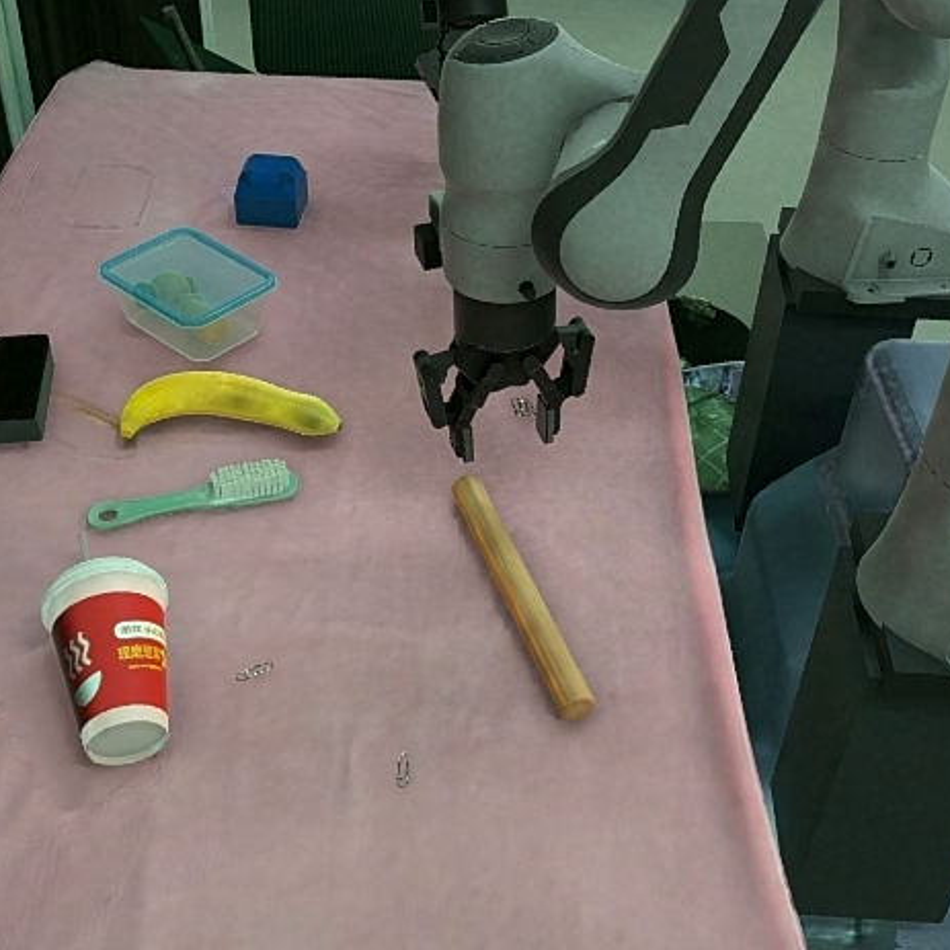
The real width of the blue toy block seen at (278,187) is roughly 8.0 centimeters.
A straight line from the blue toy block seen at (278,187) to the yellow banana seen at (236,388) would be 33.4 centimeters long.
The nearer to the camera, of the blue toy block seen at (278,187) and the green brush seen at (206,497), is the green brush.
The z-distance from the camera to the wooden rod seen at (561,661) is 92.9 centimeters.
